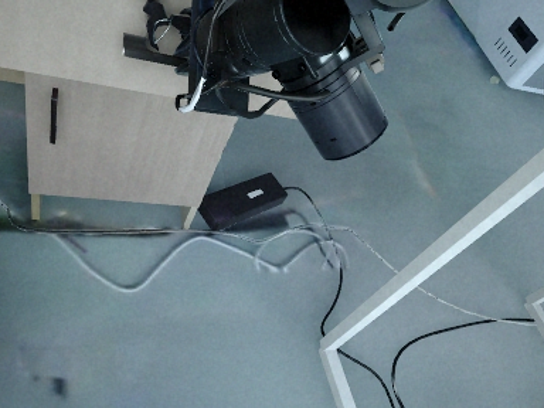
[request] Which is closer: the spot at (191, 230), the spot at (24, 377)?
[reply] The spot at (24, 377)
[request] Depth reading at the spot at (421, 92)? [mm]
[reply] 1918mm
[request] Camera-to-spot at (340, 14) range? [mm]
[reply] 308mm
